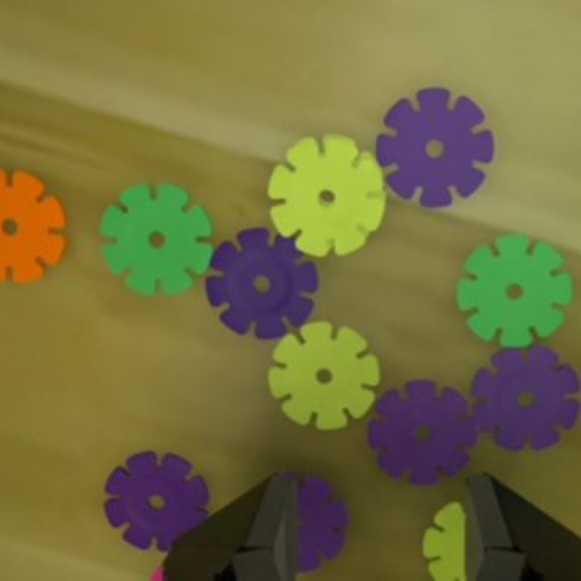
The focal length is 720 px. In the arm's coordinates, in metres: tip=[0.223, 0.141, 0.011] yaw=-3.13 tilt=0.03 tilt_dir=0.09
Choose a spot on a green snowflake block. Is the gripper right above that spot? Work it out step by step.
Green snowflake block: at (144, 271)
Spot straight below the gripper: (384, 474)
Offset right in the picture ≈ -0.069 m
Offset up in the picture ≈ 0.063 m
Picture right, in the arm's axes = (cos(yaw), sin(yaw)) = (cos(-3.13), sin(-3.13)) = (-1.000, -0.012)
Picture up, in the arm's axes = (-sin(yaw), cos(yaw)) = (0.012, -1.000)
Move = offset right × picture right + offset up × picture up = -0.069 × (-1.000, -0.012) + 0.063 × (0.012, -1.000) = (0.070, -0.062) m
New position = tip + move = (0.223, 0.141) + (0.070, -0.062) = (0.293, 0.079) m
Distance to move = √(0.070² + (-0.062)²) = 0.094 m
Lined up (within 0.02 m)? 0.094 ≥ 0.02, so no
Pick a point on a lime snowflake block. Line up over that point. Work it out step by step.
Lime snowflake block: at (320, 223)
Spot straight below the gripper: (384, 474)
Offset right in the picture ≈ -0.018 m
Offset up in the picture ≈ 0.077 m
Picture right, in the arm's axes = (cos(yaw), sin(yaw)) = (cos(-3.13), sin(-3.13)) = (-1.000, -0.012)
Picture up, in the arm's axes = (-sin(yaw), cos(yaw)) = (0.012, -1.000)
Move = offset right × picture right + offset up × picture up = -0.018 × (-1.000, -0.012) + 0.077 × (0.012, -1.000) = (0.019, -0.077) m
New position = tip + move = (0.223, 0.141) + (0.019, -0.077) = (0.242, 0.064) m
Distance to move = √(0.019² + (-0.077)²) = 0.079 m
Lined up already (within 0.02 m)? 0.079 ≥ 0.02, so no
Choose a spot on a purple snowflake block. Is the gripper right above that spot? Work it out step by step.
Purple snowflake block: at (409, 137)
Spot straight below the gripper: (384, 474)
Offset right in the picture ≈ 0.006 m
Offset up in the picture ≈ 0.100 m
Picture right, in the arm's axes = (cos(yaw), sin(yaw)) = (cos(-3.13), sin(-3.13)) = (-1.000, -0.012)
Picture up, in the arm's axes = (-sin(yaw), cos(yaw)) = (0.012, -1.000)
Move = offset right × picture right + offset up × picture up = 0.006 × (-1.000, -0.012) + 0.100 × (0.012, -1.000) = (-0.005, -0.100) m
New position = tip + move = (0.223, 0.141) + (-0.005, -0.100) = (0.218, 0.041) m
Distance to move = √((-0.005)² + (-0.100)²) = 0.100 m
Lined up (within 0.02 m)? 0.100 ≥ 0.02, so no
